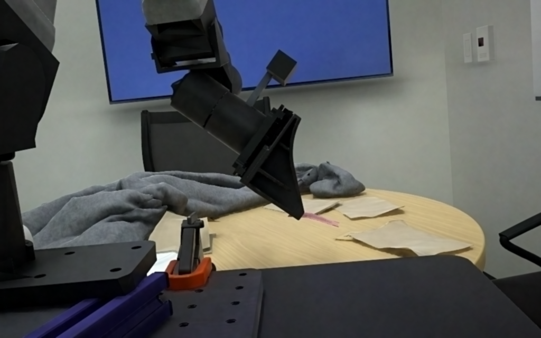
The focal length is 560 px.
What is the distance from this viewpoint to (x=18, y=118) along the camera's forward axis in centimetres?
29.9

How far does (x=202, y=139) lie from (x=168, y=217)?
953mm

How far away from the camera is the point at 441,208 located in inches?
39.81

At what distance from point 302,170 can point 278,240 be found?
0.401 meters

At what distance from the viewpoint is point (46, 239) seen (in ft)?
3.080

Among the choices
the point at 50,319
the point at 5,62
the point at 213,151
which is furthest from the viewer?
the point at 213,151

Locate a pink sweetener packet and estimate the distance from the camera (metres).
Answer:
[327, 221], 0.670 metres

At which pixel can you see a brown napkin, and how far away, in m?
[427,244], 0.795 m

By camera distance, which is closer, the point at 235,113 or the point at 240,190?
the point at 235,113

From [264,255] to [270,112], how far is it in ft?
0.905

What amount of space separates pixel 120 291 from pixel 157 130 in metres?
1.654

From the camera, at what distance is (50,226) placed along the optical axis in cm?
95.3

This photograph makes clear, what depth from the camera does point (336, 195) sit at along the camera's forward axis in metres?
1.196

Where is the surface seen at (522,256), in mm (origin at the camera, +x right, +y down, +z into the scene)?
(596, 207, 1323)

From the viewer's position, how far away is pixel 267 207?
1.162 meters

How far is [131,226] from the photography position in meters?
0.921

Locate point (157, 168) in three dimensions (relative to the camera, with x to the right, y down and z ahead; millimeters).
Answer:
(-377, -3, 1865)

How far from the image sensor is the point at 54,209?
100.3 centimetres

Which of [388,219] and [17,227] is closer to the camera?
[17,227]
